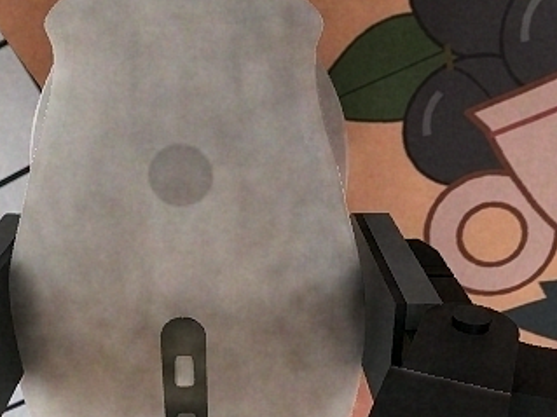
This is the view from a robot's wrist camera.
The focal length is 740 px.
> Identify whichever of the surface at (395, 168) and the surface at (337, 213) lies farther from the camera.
The surface at (395, 168), it's more distant.
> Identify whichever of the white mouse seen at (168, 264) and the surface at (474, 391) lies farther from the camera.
The white mouse seen at (168, 264), it's more distant.
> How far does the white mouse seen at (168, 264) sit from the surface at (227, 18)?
My estimate is 3.6 centimetres.
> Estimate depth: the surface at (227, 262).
About 10.7 centimetres from the camera.
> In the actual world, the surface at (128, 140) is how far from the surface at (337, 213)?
Around 3.4 centimetres, point to point.
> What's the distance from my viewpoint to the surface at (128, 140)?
Roughly 10.0 centimetres.
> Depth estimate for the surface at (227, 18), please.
The surface at (227, 18) sits about 10.1 centimetres away.
